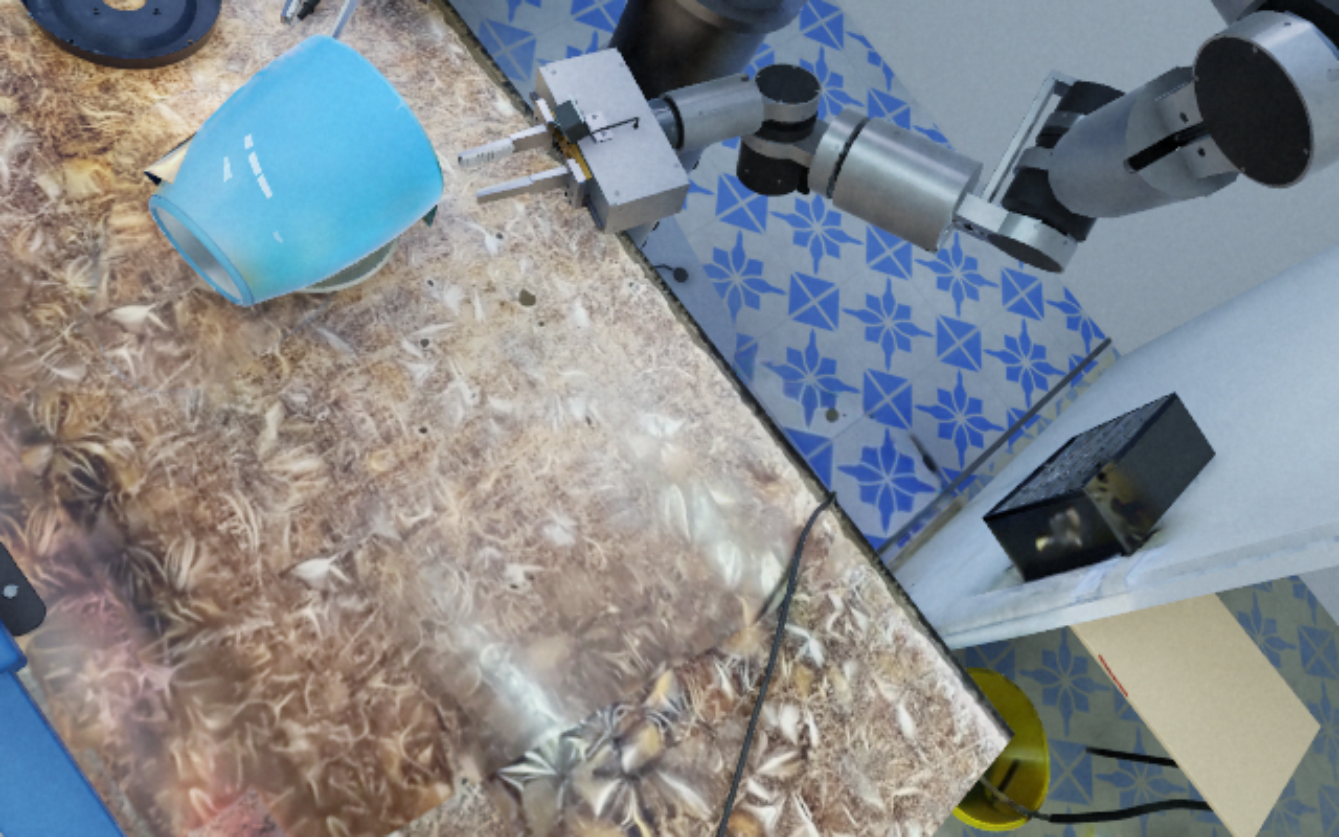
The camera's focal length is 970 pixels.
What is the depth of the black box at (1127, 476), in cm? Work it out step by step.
Actual size: about 31.8 cm
Edge pixels: (1008, 557), (1200, 428)
Size in pixels = sqrt((1200 - 1008)^2 + (557 - 428)^2) = 231 px
Distance = focal length * actual size / size in pixels = 970 * 31.8 / 231 = 133.5 cm
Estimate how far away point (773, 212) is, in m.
2.316
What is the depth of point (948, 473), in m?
2.231
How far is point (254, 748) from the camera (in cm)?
67.9
